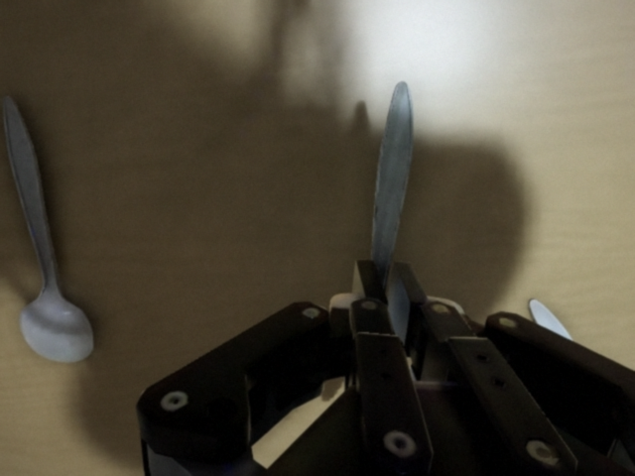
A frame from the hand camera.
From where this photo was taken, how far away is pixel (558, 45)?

Around 182 mm.

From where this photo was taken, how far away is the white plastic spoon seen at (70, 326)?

Around 214 mm.

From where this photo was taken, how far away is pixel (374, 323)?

Around 118 mm.

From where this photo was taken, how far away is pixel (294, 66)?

Around 185 mm.

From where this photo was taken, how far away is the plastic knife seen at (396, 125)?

Around 152 mm.

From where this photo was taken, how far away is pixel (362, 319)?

Around 119 mm.

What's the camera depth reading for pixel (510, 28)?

Around 180 mm.

